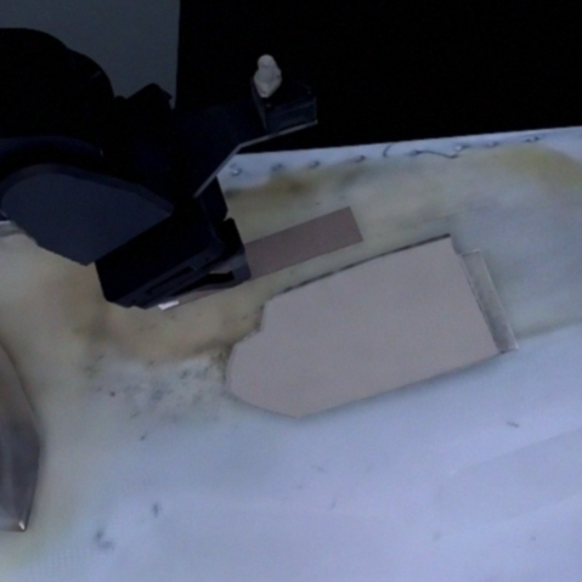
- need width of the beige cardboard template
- 7.7 cm
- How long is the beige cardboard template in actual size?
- 14.9 cm
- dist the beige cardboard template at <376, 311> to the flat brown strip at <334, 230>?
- 6.1 cm
